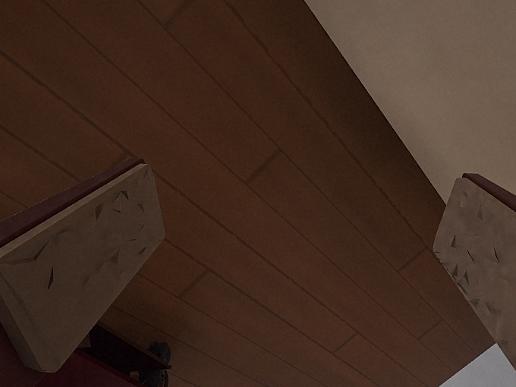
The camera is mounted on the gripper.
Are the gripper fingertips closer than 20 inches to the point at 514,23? yes
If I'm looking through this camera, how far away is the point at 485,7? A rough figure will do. About 10 inches.
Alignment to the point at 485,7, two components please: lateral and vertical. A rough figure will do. You'd go 7 inches right and 3 inches up.
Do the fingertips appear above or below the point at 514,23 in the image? In the image, the fingertips are below the point at 514,23.
